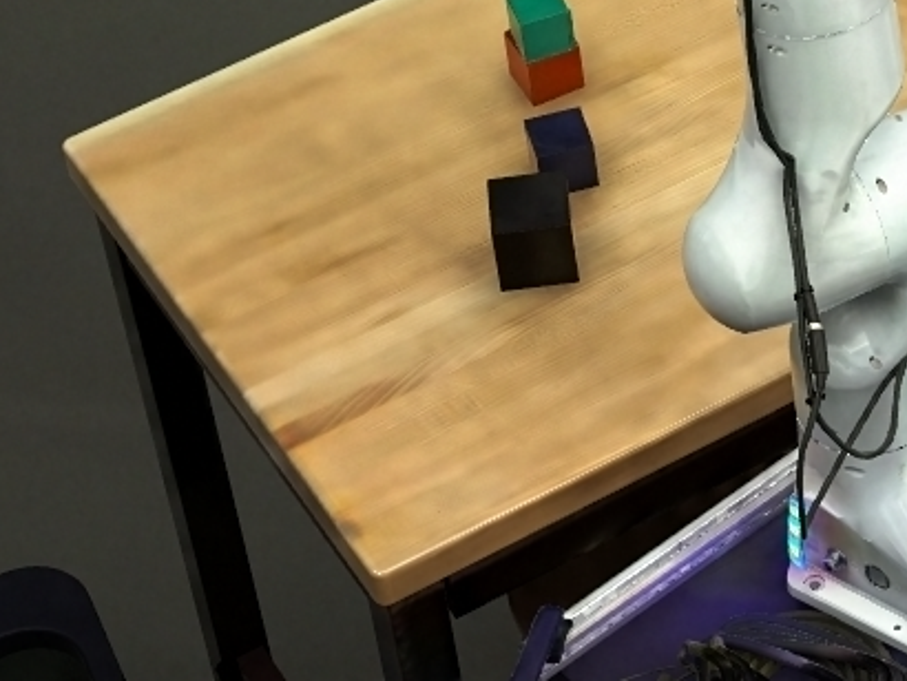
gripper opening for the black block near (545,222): 0.07 metres
